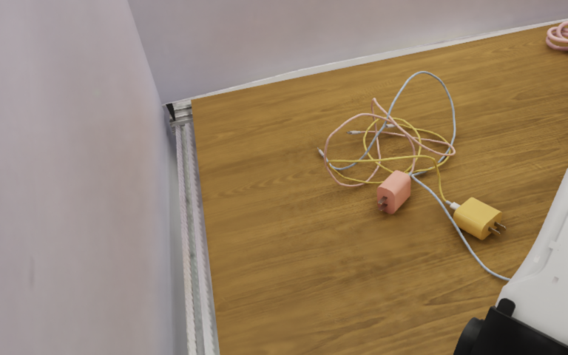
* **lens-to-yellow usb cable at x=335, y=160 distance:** 69 cm
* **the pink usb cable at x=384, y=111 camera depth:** 74 cm
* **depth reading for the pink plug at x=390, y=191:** 71 cm
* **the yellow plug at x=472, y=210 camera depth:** 68 cm
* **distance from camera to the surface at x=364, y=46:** 109 cm
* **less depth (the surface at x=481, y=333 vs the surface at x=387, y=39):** The surface at x=481, y=333
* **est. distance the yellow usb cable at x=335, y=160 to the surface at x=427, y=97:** 35 cm
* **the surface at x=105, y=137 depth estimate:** 57 cm
